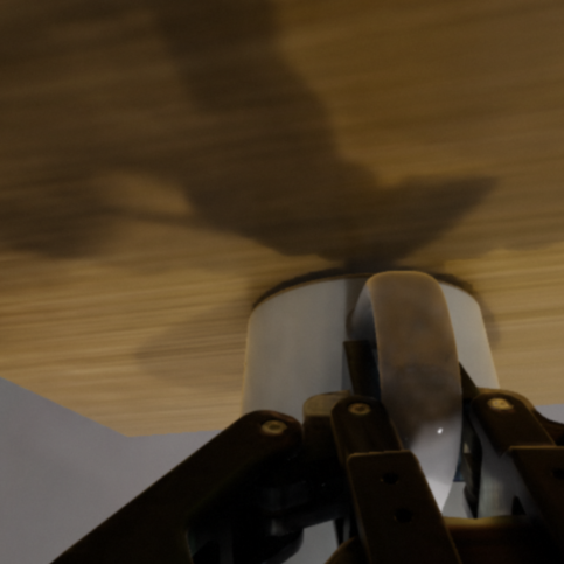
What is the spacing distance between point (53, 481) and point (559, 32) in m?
0.586

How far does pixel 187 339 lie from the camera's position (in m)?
0.254

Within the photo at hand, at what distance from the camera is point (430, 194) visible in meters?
0.161

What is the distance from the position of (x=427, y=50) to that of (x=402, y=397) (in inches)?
2.81

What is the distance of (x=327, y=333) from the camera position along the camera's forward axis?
0.608 feet

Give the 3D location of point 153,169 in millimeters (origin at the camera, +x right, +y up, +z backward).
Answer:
(-32, 28, -150)

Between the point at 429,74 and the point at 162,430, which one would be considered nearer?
the point at 429,74

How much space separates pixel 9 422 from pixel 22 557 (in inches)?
5.07

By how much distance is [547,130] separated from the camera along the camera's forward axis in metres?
0.138

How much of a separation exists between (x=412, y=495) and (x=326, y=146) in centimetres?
8.3

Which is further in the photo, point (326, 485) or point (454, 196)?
point (454, 196)

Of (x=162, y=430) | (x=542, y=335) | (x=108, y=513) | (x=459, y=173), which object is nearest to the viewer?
(x=459, y=173)

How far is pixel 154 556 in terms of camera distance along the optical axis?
0.283 feet

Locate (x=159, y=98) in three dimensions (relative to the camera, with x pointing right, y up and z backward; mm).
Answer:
(-26, 39, -128)

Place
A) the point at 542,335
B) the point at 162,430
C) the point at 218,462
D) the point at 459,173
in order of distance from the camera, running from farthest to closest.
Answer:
1. the point at 162,430
2. the point at 542,335
3. the point at 459,173
4. the point at 218,462

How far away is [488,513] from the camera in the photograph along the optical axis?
114 mm

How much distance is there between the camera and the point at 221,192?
159 millimetres

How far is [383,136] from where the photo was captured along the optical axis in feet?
0.456

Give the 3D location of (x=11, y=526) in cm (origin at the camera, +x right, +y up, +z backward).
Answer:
(-24.8, -22.3, -56.9)

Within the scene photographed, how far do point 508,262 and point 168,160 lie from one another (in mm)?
116

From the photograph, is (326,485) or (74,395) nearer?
(326,485)

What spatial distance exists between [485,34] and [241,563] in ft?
0.364

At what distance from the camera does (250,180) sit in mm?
154
